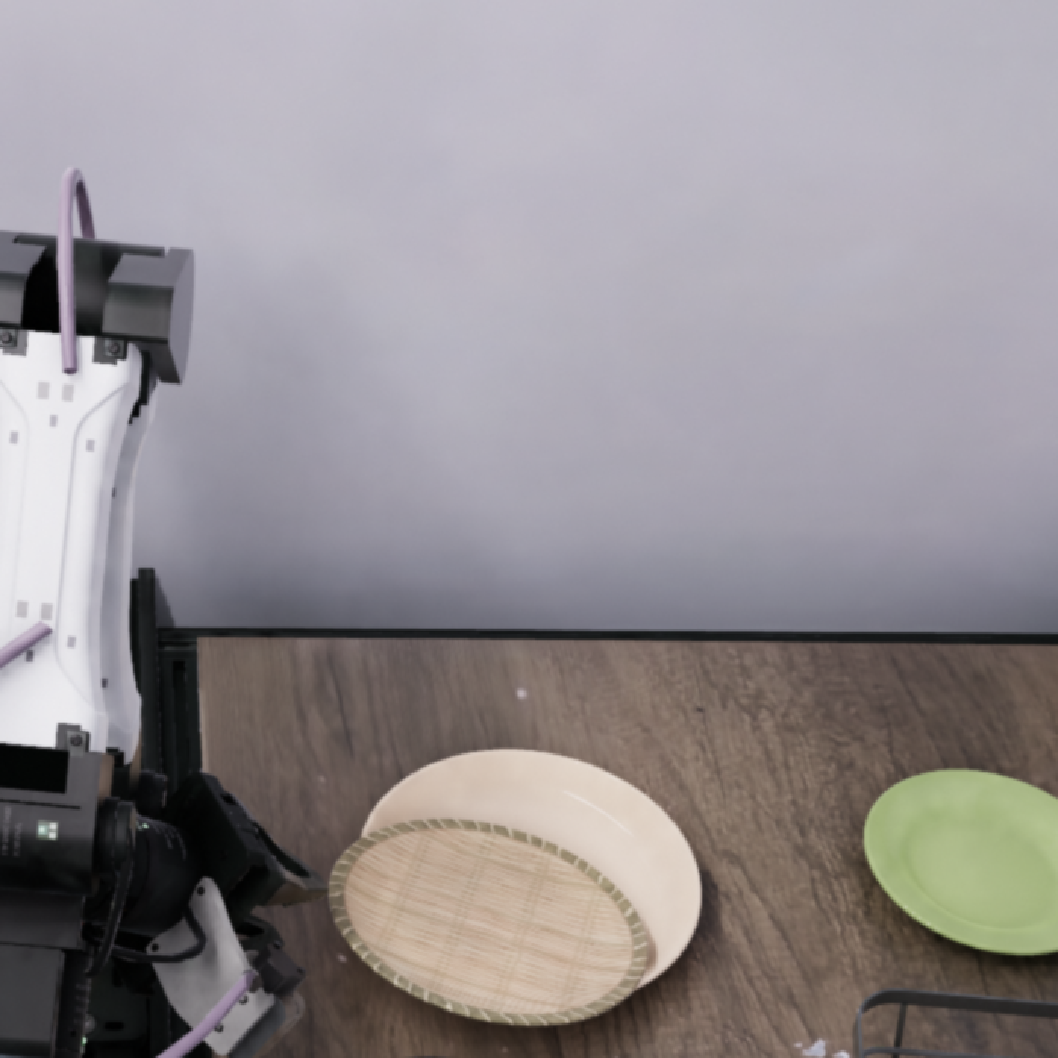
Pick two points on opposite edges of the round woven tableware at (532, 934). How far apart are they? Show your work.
Physical size ≈ 18.2 cm
Opposite edges: (330, 877), (645, 967)
Size in the image = √((645 - 330)² + (967 - 877)²) = 328 px
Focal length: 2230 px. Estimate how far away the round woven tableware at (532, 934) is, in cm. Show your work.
Depth = focal length · physical size / size in the image = 2230 · 18.2 / 328 = 123.7 cm
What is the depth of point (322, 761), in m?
1.373
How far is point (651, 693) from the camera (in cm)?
144.2
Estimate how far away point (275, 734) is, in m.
1.388
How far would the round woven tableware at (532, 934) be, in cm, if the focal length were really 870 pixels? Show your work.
Depth = focal length · physical size / size in the image = 870 · 18.2 / 328 = 48.3 cm
